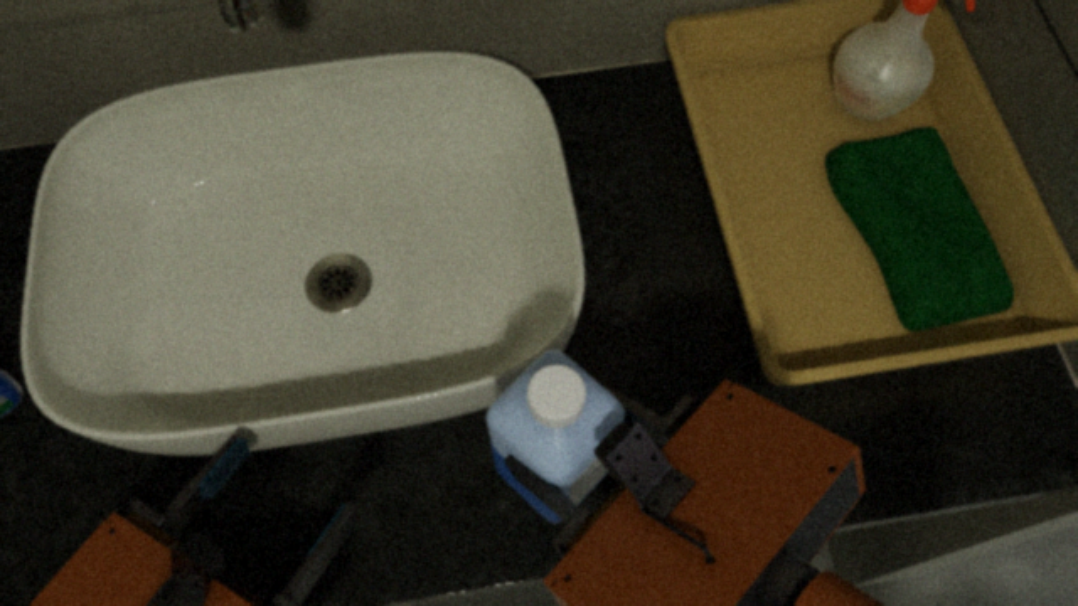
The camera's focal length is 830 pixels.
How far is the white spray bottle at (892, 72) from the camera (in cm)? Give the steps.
Actual size ≈ 9.4 cm
Edges: (864, 25), (912, 104)
Size in pixels = √((912 − 864)² + (104 − 25)²) = 92 px
Depth = focal length × actual size ÷ size in pixels = 830 × 9.4 ÷ 92 = 84.8 cm
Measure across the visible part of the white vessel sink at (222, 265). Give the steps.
Actual size ≈ 46.4 cm
Edges: (23, 294), (575, 215)
Size in pixels = √((575 − 23)² + (294 − 215)²) = 558 px
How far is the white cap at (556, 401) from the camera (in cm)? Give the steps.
Actual size ≈ 3.6 cm
Edges: (556, 363), (556, 427)
Size in pixels = 427 − 363 = 64 px
Depth = focal length × actual size ÷ size in pixels = 830 × 3.6 ÷ 64 = 46.7 cm
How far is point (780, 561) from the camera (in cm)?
40.9
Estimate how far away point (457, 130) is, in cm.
82.7
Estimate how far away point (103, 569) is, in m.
0.53
